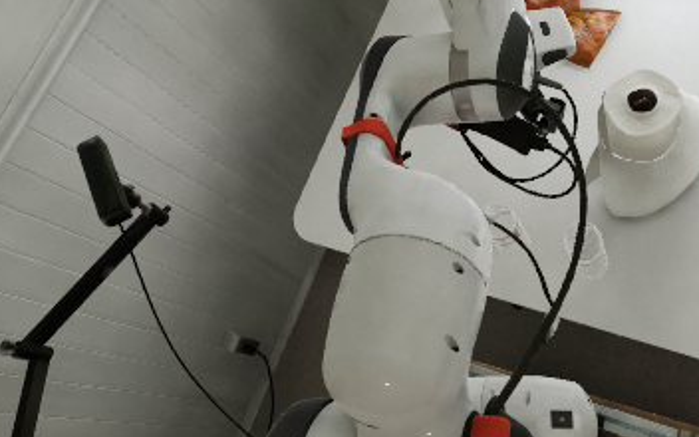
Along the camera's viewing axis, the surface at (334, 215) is 1377 millimetres out.
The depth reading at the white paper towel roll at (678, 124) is 814 millimetres.
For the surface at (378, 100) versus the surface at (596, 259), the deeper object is the surface at (596, 259).
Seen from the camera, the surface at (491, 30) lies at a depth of 543 millimetres.
